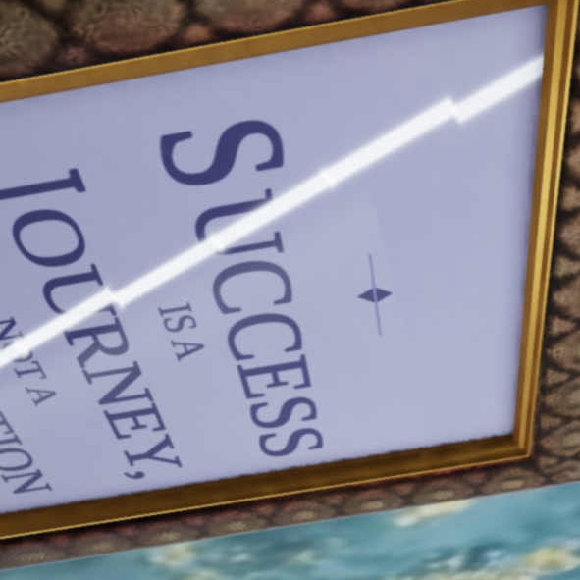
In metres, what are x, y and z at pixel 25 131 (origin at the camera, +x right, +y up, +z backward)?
(-0.048, 0.029, -0.149)

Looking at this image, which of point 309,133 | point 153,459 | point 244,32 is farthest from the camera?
point 153,459

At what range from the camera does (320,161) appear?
0.16m

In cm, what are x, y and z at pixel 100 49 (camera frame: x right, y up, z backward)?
(-3.0, 3.9, -13.0)

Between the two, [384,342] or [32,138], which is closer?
[32,138]

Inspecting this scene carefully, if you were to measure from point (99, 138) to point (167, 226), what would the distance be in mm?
25

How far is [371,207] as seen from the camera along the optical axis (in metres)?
0.17

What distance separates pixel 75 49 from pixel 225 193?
4.5 cm

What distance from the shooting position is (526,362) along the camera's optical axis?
21.0 cm

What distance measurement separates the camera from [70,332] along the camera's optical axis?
192 millimetres

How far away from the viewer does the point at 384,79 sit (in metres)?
0.15

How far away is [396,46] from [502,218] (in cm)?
5.1

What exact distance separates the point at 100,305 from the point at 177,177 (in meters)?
0.04

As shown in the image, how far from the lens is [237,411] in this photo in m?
0.22

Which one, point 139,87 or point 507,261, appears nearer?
point 139,87

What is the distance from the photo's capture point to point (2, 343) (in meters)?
0.19

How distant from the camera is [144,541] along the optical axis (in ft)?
0.84

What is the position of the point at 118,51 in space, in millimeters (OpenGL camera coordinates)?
(-28, 38, -131)

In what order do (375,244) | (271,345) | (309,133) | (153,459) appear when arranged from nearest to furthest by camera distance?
1. (309,133)
2. (375,244)
3. (271,345)
4. (153,459)

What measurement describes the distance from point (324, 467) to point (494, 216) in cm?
9.9

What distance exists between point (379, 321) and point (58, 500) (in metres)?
0.11

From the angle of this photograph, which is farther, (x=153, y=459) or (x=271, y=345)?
(x=153, y=459)

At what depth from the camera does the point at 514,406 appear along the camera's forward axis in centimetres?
23.1
